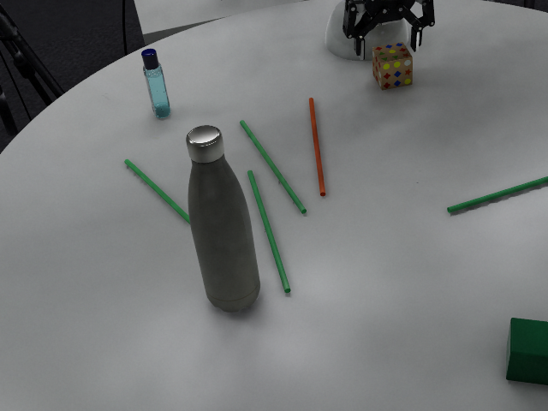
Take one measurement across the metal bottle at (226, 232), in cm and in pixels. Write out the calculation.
Actual size ≈ 6.8 cm
Endpoints: (193, 239), (251, 228)
Apparent size = √((251 - 193)² + (239 - 228)²) = 59 px
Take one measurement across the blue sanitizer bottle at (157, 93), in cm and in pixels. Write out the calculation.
Actual size ≈ 8.7 cm
Endpoints: (152, 69), (163, 118)
Apparent size = √((163 - 152)² + (118 - 69)²) = 50 px
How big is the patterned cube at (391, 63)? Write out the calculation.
Actual size ≈ 7.3 cm
Endpoints: (388, 44), (396, 87)
Apparent size = √((396 - 388)² + (87 - 44)²) = 44 px
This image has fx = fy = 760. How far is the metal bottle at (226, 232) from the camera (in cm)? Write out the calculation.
Distance from the camera = focal length · actual size / apparent size = 760 · 6.8 / 59 = 87.6 cm
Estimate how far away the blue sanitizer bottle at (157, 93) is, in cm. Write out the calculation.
Distance from the camera = focal length · actual size / apparent size = 760 · 8.7 / 50 = 132.2 cm
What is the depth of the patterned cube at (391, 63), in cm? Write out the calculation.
Distance from the camera = focal length · actual size / apparent size = 760 · 7.3 / 44 = 126.1 cm
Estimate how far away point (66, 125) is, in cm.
129.9
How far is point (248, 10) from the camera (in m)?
1.56
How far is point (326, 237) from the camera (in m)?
1.03
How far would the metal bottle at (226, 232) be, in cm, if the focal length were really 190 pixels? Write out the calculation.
Distance from the camera = focal length · actual size / apparent size = 190 · 6.8 / 59 = 21.9 cm
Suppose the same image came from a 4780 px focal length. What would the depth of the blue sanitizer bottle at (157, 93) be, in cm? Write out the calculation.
Distance from the camera = focal length · actual size / apparent size = 4780 · 8.7 / 50 = 831.7 cm
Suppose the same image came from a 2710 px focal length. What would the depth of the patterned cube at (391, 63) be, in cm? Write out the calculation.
Distance from the camera = focal length · actual size / apparent size = 2710 · 7.3 / 44 = 449.6 cm
